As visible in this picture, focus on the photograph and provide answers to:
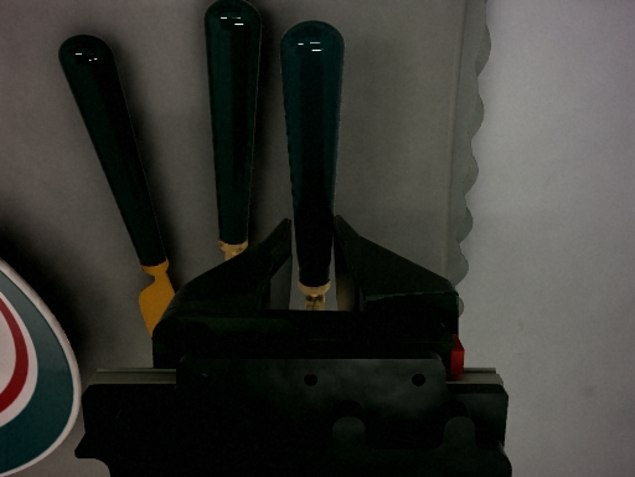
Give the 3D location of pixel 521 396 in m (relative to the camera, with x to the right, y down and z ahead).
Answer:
(0.103, 0.080, 0.314)

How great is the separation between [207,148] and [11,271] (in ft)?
0.270

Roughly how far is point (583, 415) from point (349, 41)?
0.783ft

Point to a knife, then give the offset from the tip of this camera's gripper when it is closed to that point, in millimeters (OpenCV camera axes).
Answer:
(111,140), offset (-66, -42, -10)

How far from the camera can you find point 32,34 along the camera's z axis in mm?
191

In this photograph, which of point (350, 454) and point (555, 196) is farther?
point (555, 196)

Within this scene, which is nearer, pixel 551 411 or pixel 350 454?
pixel 350 454

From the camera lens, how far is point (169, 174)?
0.224 meters

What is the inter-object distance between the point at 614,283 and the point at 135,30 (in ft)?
0.698

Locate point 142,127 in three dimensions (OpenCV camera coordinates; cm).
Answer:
(-6.0, -3.8, 21.2)

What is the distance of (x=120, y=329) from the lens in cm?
27.6

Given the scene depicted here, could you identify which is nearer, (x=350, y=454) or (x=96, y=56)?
(x=350, y=454)

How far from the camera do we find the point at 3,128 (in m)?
0.212

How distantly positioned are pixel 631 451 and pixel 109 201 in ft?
1.001

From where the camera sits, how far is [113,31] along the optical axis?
0.190 m

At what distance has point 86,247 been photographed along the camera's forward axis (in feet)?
0.807

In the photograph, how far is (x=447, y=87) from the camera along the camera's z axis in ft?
0.656

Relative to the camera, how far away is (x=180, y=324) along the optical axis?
12.6 centimetres
